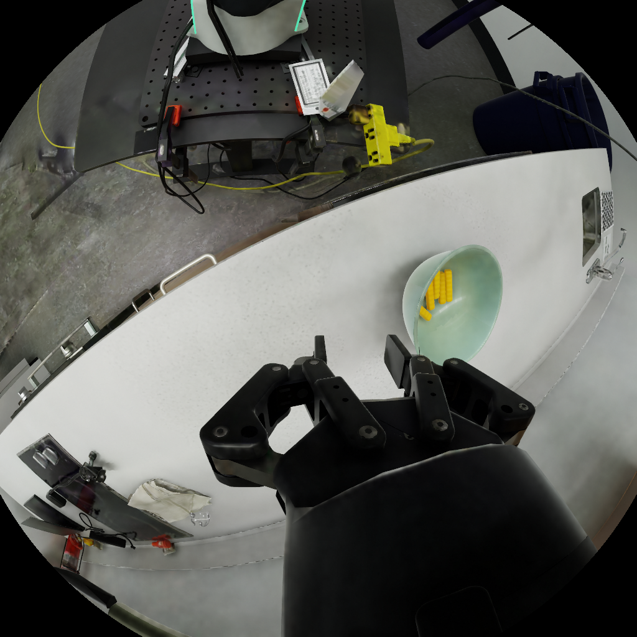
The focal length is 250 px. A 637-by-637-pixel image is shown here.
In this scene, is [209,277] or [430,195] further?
[430,195]

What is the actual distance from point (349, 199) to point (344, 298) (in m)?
0.144

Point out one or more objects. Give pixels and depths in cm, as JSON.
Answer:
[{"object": "beige folded cloth", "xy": [164, 505], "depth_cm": 36.8}]

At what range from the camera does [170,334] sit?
0.903 feet

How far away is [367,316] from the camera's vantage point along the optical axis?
0.339 metres

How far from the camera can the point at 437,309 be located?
35.6 cm

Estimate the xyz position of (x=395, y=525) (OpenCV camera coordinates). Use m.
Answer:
(0.012, 0.033, 0.029)

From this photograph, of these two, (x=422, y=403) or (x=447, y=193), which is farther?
(x=447, y=193)

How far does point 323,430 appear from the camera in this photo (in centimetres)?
8.1

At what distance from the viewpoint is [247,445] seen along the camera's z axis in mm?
71

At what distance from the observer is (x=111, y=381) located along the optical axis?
0.270 meters

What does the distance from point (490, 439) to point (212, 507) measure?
2.020 ft

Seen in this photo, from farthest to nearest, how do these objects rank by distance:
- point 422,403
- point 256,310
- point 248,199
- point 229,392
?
point 248,199
point 229,392
point 256,310
point 422,403

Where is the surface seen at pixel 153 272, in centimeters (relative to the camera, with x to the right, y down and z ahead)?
(-77.6, -21.9, 99.3)

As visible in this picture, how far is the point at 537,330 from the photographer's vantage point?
507mm

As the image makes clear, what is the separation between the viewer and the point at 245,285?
0.920 ft

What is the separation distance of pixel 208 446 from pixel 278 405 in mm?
50

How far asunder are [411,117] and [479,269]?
1.287 m
